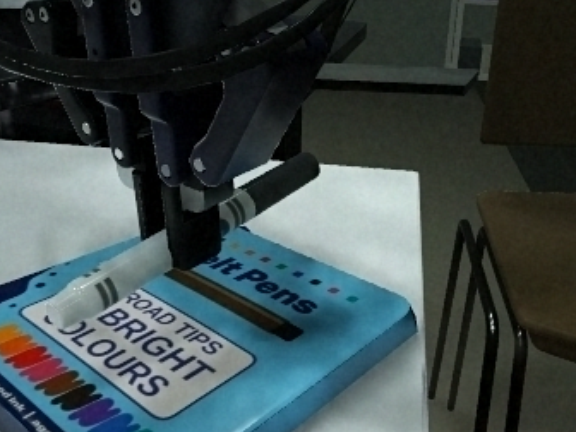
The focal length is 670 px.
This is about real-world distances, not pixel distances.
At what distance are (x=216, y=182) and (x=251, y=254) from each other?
14.4 cm

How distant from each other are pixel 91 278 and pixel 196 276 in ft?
0.334

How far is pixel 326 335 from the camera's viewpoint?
295 millimetres

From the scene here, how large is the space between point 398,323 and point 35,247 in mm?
225

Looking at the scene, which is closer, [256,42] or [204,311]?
[256,42]

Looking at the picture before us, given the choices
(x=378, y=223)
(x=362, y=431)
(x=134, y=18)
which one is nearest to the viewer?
(x=134, y=18)

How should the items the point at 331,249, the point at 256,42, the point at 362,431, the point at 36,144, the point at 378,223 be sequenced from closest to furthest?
1. the point at 256,42
2. the point at 362,431
3. the point at 331,249
4. the point at 378,223
5. the point at 36,144

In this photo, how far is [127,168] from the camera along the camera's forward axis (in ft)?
0.860

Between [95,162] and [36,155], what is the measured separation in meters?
0.051

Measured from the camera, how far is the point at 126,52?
0.232 m

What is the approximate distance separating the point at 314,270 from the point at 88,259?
0.387ft

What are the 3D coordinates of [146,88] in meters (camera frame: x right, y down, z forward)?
(-0.037, -0.033, 0.176)

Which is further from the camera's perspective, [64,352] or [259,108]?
[64,352]

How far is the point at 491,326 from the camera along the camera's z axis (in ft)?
2.667

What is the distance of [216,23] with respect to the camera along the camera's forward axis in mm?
204

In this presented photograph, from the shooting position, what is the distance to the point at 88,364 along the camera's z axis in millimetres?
276

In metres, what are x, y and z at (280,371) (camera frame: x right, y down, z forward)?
(-0.003, 0.062, 0.273)

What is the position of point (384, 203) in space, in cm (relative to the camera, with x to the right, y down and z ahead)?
(7.0, -0.9, 47.4)

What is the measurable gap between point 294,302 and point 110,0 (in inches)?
6.28

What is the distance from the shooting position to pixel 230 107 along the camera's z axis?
203 millimetres

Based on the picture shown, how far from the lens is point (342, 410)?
0.916 feet

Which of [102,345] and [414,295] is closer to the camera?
[102,345]

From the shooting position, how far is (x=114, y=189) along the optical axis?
19.25 inches
